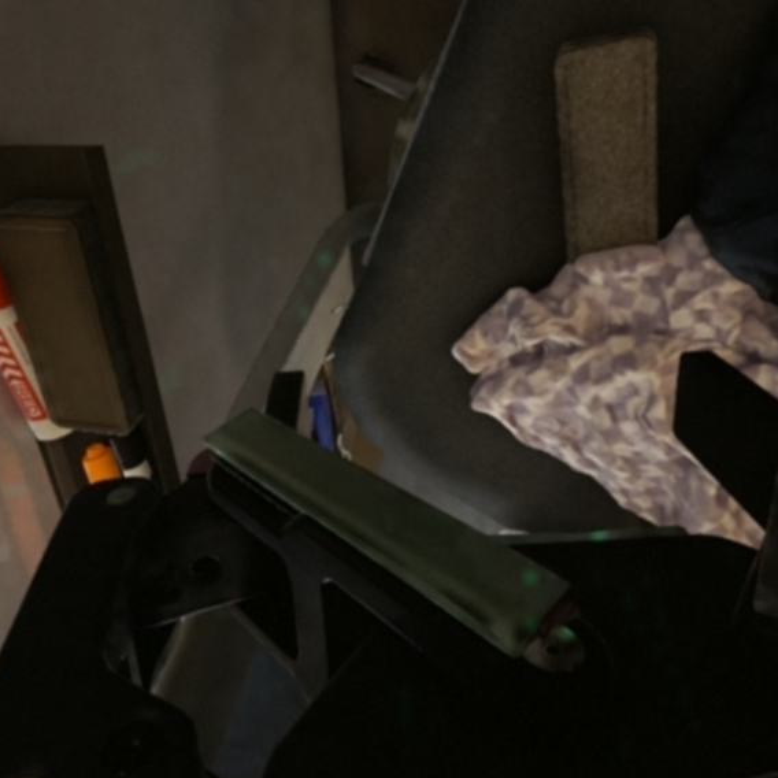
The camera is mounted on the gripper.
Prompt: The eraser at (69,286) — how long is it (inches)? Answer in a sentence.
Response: The true length of the eraser at (69,286), not its pixel size, is 5.1 inches.

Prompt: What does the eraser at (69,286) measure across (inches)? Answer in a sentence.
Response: Side to side, the width of the eraser at (69,286) is about 2.1 inches.

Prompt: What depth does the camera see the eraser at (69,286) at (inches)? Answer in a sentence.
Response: In this image, the depth of the eraser at (69,286) is roughly 13.3 inches.

